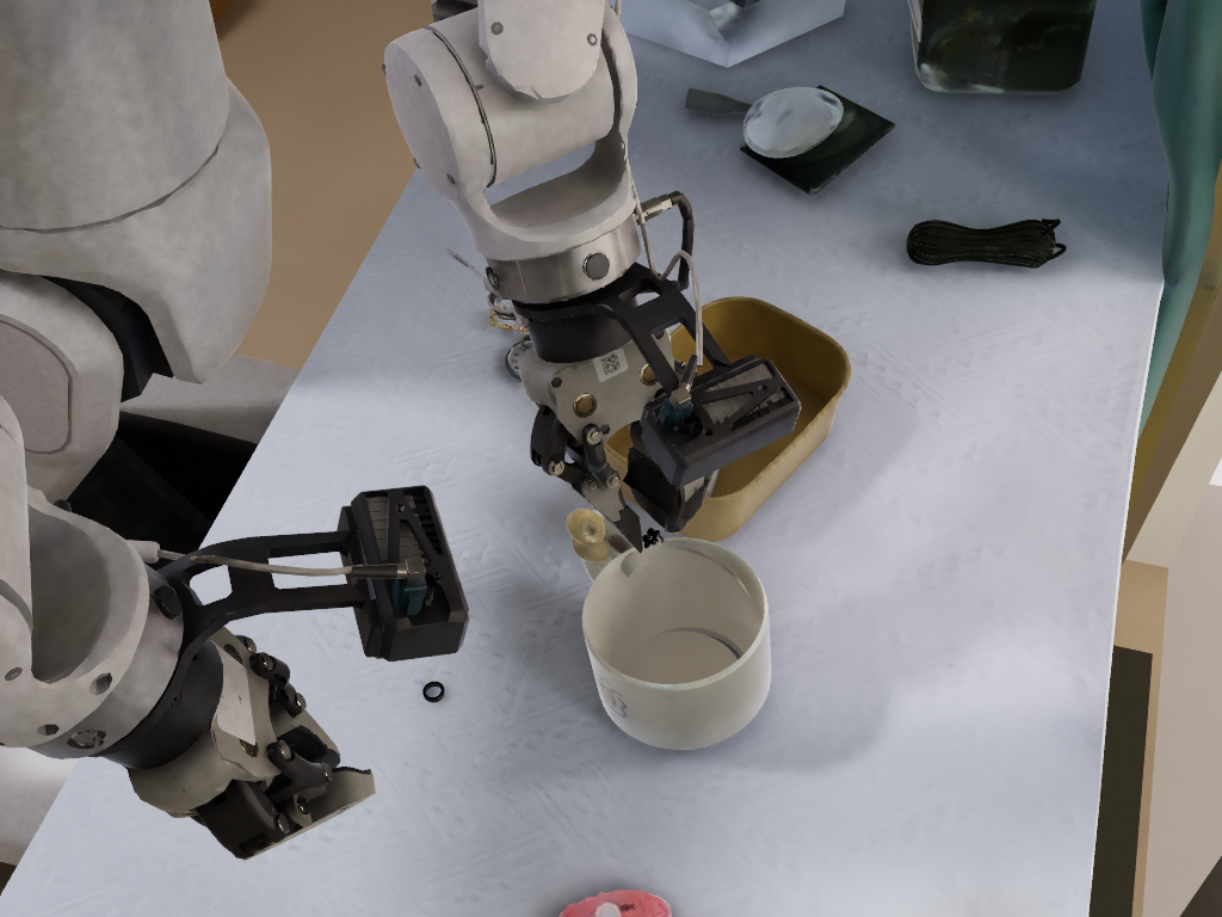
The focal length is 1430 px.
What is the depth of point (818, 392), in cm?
100.8
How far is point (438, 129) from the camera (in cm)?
62.6
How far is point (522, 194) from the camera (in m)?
0.719
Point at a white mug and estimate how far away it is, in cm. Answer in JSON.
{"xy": [676, 658], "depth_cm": 88.3}
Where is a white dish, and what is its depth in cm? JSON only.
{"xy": [792, 121], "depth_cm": 113.9}
